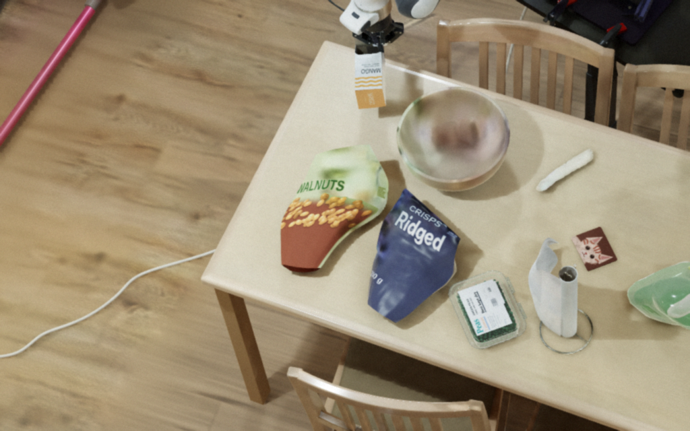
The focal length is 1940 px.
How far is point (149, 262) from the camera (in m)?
5.664
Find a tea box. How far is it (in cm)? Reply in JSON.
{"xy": [366, 59], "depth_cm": 480.7}
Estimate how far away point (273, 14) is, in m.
6.064
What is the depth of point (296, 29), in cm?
602.6
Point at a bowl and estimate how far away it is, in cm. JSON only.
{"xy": [445, 136], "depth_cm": 487.5}
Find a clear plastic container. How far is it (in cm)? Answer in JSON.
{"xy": [488, 316], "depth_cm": 457.5}
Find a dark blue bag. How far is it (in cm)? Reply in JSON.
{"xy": [412, 265], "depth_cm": 464.0}
